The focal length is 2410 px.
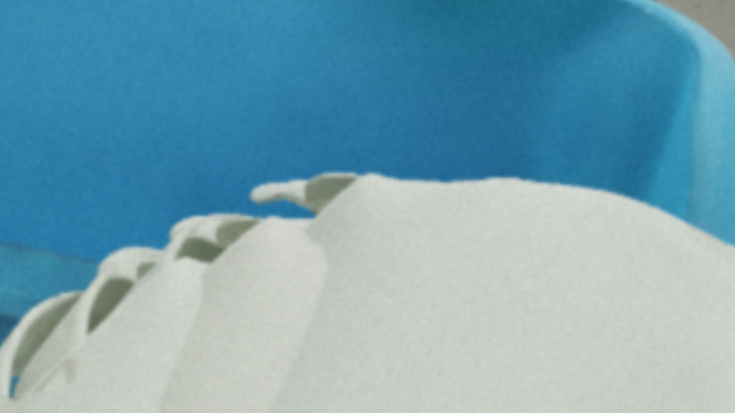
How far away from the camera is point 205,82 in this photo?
0.692 metres

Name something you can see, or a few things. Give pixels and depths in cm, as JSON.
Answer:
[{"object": "pale cap", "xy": [272, 325], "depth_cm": 34.1}]

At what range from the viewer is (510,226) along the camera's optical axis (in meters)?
0.328

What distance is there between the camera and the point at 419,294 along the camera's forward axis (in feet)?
1.075

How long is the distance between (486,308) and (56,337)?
0.094m

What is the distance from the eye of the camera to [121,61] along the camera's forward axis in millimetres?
692

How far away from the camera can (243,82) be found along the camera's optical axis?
0.690 meters

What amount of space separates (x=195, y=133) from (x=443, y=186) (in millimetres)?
359

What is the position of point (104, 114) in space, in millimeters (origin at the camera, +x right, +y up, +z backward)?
(-76, 27, -700)

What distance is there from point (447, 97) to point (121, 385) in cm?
34.0

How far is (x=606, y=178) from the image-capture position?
2.225ft

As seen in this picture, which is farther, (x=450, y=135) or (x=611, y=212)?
(x=450, y=135)

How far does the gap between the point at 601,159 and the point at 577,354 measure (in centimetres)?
37.1

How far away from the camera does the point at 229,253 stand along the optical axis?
36.1 centimetres

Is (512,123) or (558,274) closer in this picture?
(558,274)

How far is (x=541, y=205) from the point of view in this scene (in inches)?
12.99

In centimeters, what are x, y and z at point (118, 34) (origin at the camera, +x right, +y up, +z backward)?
(-7.1, 4.9, -68.9)
